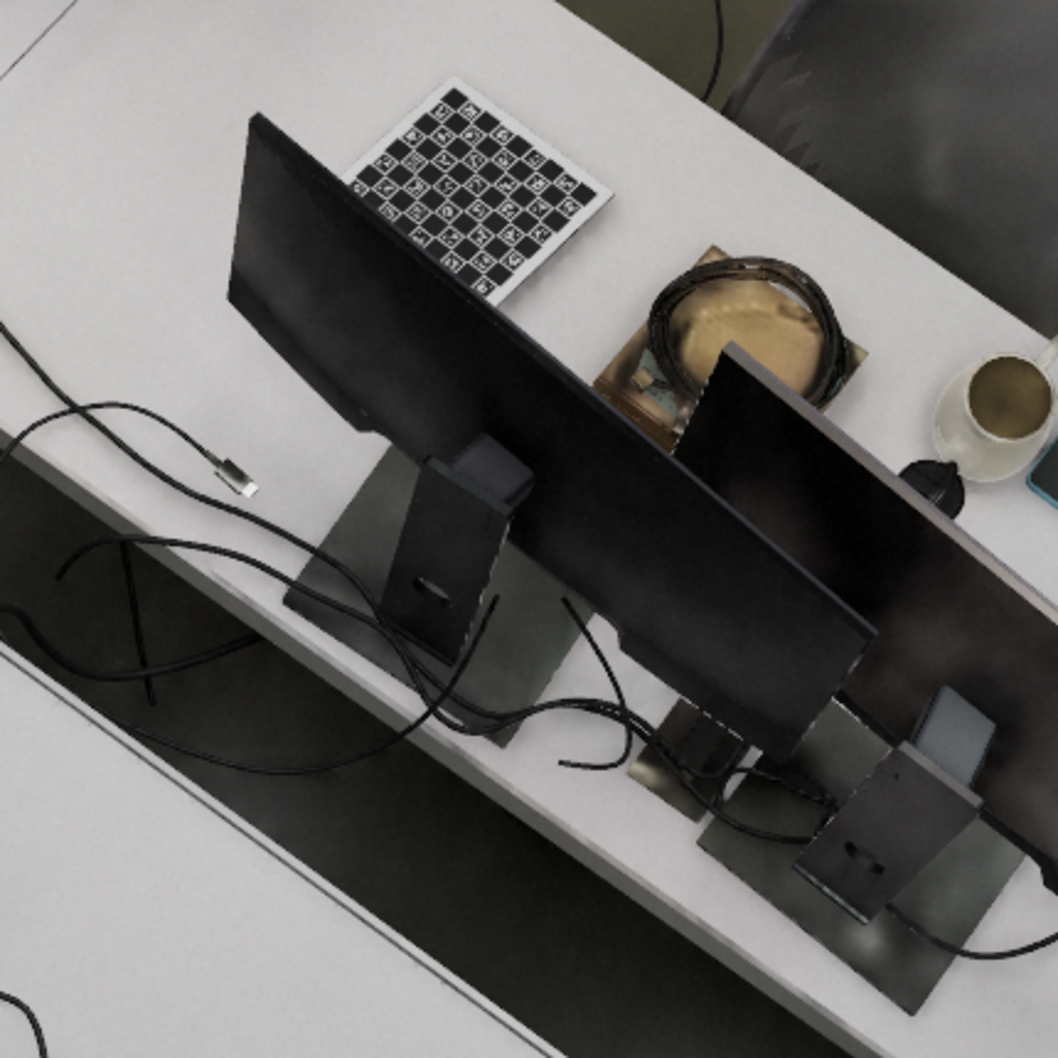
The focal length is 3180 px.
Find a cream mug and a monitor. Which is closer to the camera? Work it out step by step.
Cream mug: at (1010, 419), depth ~ 283.7 cm
Monitor: at (493, 434), depth ~ 243.2 cm
Comparison: 243.2 < 283.7
Answer: monitor
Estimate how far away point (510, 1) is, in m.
3.041
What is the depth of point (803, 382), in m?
2.866
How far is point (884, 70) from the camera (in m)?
2.967
